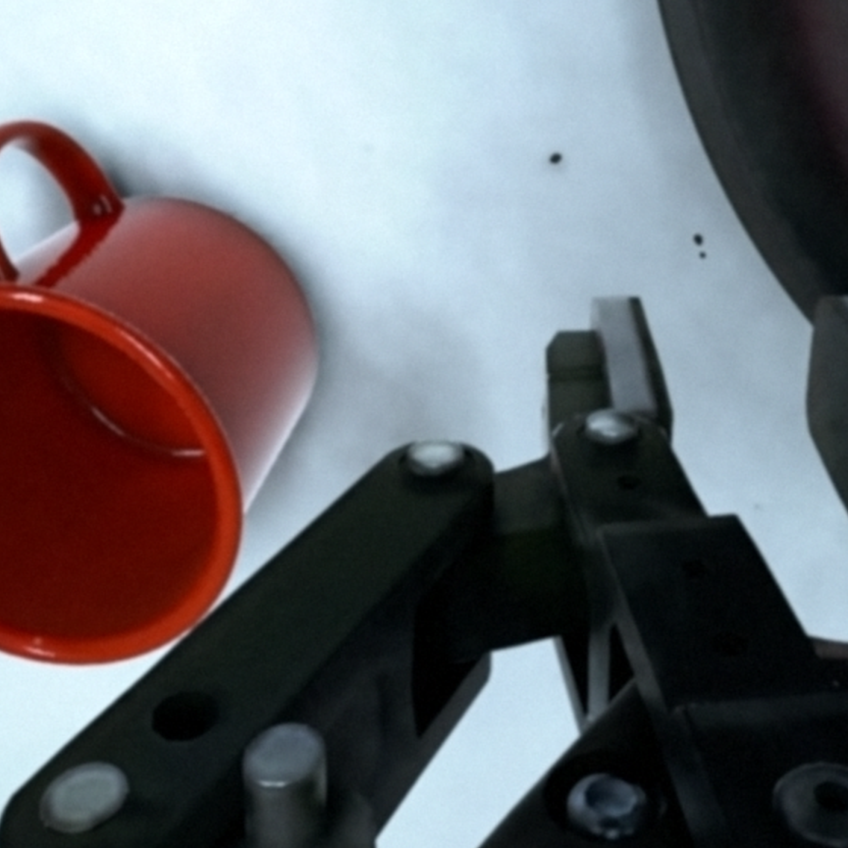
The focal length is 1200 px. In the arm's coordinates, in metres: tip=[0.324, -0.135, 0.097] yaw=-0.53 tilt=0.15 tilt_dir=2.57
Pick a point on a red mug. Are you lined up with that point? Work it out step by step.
Red mug: pixel (32, 379)
Spot straight below the gripper: (705, 134)
Error right in the picture ~ -0.174 m
Error up in the picture ~ -0.072 m
Picture right, in the arm's axes = (cos(yaw), sin(yaw)) = (cos(-0.53), sin(-0.53)) = (0.863, -0.506)
Picture up, in the arm's axes = (-sin(yaw), cos(yaw)) = (0.506, 0.863)
Move = error right * picture right + error up * picture up = -0.174 * (0.863, -0.506) + (-0.072) * (0.506, 0.863) = (-0.187, 0.026) m
New position = tip + move = (0.324, -0.135) + (-0.187, 0.026) = (0.137, -0.109) m
Distance to move = sqrt((-0.187)**2 + 0.026**2) = 0.189 m
Lined up (within 0.02 m)? 0.189 >= 0.02, so no
